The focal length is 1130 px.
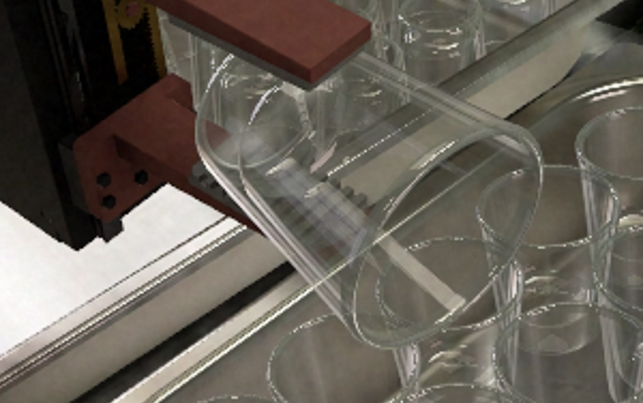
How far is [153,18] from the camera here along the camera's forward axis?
0.294m

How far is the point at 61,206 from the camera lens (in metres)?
0.308

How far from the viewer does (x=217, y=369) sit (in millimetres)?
384

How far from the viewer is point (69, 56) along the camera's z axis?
0.279 metres

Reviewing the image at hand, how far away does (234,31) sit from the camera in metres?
0.229

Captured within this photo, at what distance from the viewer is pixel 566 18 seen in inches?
21.34

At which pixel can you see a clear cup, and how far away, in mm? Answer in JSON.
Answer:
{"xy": [369, 148], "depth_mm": 210}

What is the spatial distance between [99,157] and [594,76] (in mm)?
268

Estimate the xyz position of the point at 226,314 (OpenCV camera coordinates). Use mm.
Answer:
(-43, 50, 501)

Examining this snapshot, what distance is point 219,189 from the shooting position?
26.9cm

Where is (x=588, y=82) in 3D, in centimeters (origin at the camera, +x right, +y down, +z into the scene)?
(11.1, -4.9, 48.8)

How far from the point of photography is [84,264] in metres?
0.531
